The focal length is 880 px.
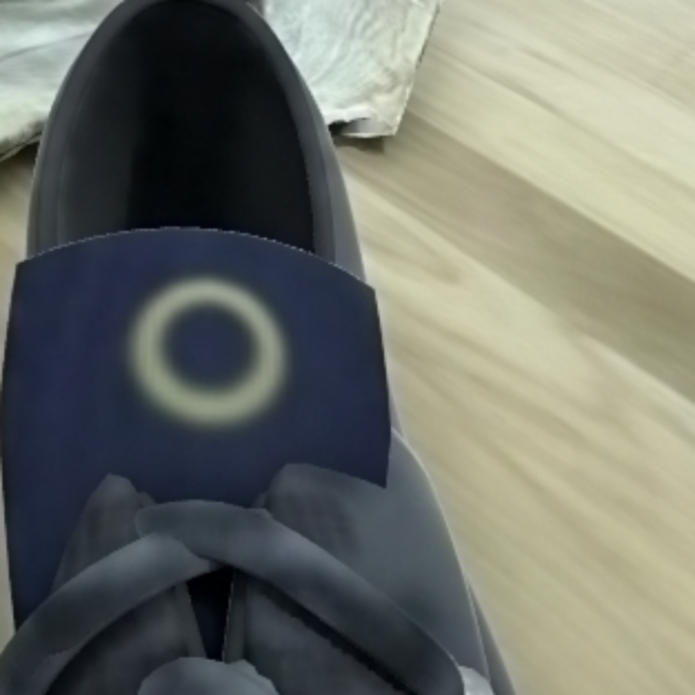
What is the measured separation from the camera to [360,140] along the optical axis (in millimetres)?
259

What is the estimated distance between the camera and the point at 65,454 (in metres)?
0.08

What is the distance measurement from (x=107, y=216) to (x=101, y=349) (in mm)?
86

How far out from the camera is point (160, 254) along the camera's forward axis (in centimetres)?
9.0

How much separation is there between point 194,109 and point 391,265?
0.07 metres

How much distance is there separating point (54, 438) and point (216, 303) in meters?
0.02

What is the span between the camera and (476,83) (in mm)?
299

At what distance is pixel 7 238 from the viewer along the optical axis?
0.645 ft

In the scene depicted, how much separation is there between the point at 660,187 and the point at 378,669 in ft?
0.76

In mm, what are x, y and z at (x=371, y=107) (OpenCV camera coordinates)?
(5, -63, 250)

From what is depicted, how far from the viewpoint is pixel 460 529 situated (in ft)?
0.54

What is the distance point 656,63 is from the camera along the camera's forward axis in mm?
338

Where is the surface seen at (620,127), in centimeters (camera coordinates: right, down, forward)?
(8.3, -6.7, 29.7)

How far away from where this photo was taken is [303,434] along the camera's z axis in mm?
85

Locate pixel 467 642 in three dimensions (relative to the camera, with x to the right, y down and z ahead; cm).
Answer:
(1.1, 2.8, 8.2)

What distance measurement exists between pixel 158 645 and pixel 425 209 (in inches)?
7.35

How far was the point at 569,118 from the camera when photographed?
0.29 metres

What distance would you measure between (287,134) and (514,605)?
0.299ft
